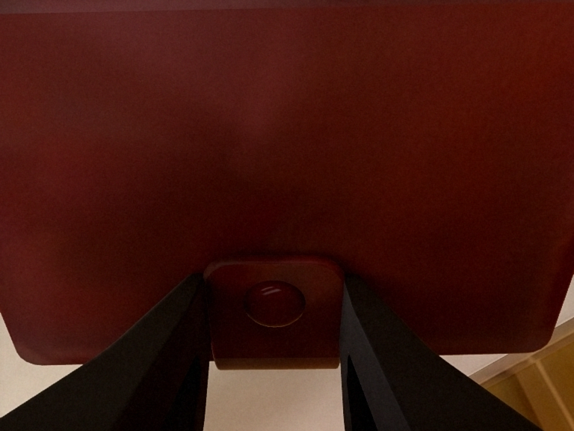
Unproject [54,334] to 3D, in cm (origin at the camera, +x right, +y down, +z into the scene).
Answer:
(-4.5, 2.3, 11.2)

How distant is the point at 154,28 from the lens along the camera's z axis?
3.09 inches

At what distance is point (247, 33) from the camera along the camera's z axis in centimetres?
7.9

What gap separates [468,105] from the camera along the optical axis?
86 millimetres

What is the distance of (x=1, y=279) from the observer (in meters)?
0.104

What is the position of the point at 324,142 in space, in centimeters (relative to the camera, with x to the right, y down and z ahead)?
(0.6, -1.1, 8.9)

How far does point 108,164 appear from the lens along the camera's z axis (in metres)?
0.091

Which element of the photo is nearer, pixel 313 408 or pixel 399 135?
pixel 399 135

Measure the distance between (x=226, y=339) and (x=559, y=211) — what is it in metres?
0.064

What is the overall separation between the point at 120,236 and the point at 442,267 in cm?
5.8

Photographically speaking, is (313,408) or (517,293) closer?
(517,293)

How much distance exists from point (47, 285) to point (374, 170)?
2.47 inches

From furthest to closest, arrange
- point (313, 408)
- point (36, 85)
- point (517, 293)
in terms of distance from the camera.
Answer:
point (313, 408), point (517, 293), point (36, 85)

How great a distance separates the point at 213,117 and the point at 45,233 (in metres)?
0.037

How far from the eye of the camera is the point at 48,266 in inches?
4.01

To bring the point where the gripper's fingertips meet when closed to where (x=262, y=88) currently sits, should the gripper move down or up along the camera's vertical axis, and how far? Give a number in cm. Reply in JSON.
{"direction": "up", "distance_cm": 3.4}

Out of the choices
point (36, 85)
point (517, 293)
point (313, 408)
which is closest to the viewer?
point (36, 85)

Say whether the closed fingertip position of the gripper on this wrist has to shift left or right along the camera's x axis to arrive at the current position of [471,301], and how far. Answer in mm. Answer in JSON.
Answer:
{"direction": "right", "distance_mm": 37}

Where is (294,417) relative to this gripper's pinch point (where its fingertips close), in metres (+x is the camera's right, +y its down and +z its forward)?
(0.007, 0.101, 0.223)

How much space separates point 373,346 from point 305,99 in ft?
0.121

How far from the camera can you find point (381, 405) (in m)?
0.067

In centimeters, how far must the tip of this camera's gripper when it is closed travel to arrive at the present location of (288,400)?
23.1

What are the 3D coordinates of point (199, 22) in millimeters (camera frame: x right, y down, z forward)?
(-12, -26, 78)

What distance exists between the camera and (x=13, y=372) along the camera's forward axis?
11.47 inches

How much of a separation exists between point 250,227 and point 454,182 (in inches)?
1.36

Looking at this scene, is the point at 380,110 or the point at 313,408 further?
the point at 313,408

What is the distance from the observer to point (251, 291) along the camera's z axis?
0.327 feet
